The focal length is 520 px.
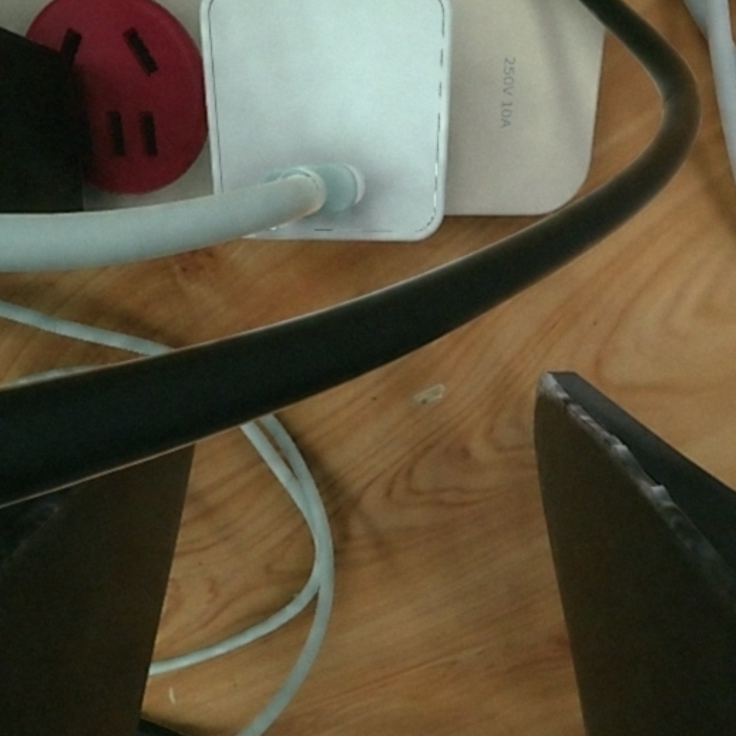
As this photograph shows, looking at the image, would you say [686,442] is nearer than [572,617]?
No

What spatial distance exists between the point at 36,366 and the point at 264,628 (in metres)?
0.11

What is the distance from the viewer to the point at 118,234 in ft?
0.11

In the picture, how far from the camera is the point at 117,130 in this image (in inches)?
4.01

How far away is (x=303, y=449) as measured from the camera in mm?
157

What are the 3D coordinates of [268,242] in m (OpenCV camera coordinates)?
(-0.026, -0.034, 0.136)

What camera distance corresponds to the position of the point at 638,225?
13.2 cm

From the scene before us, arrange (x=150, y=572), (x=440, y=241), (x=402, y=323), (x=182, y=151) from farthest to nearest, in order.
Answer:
1. (x=440, y=241)
2. (x=182, y=151)
3. (x=150, y=572)
4. (x=402, y=323)

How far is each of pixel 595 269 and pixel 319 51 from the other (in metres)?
0.10

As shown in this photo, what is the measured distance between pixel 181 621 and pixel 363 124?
0.17m

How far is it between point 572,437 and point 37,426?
0.209 ft

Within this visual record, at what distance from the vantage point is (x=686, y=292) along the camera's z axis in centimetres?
13.7

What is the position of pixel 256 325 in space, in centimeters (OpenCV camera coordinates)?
(-3.1, -1.2, 14.4)

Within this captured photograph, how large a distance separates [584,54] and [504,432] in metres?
0.10

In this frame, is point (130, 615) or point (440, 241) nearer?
point (130, 615)

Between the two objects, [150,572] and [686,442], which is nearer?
[150,572]

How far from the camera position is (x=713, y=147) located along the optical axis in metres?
0.12

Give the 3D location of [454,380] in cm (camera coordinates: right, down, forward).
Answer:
(2.5, 0.3, 14.8)

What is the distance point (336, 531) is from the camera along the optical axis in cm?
16.6

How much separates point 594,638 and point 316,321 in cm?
6.1

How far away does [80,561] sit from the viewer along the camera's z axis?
0.175 ft

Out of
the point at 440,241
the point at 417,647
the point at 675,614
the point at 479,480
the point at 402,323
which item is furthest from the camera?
the point at 417,647

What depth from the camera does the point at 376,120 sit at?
6.7 centimetres
